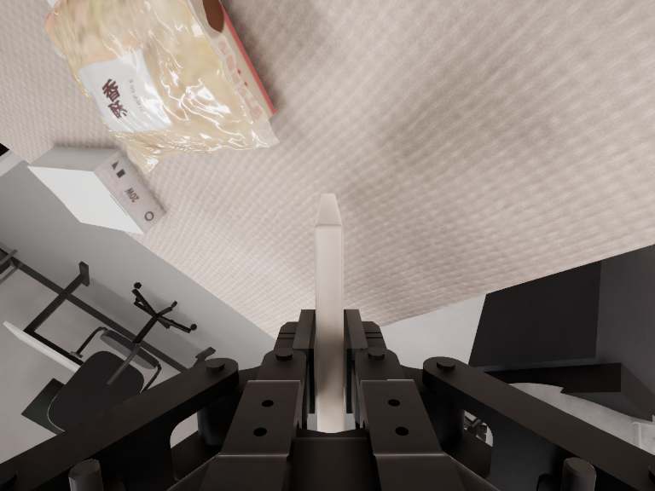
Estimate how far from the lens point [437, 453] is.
Approx. 68 millimeters
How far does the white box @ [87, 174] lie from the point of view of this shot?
Approx. 414 millimeters
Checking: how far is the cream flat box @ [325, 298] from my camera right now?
Approx. 126 millimeters
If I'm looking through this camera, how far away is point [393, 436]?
Approx. 72 millimeters
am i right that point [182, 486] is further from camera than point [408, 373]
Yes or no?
No
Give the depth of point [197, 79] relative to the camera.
Approx. 203 millimeters
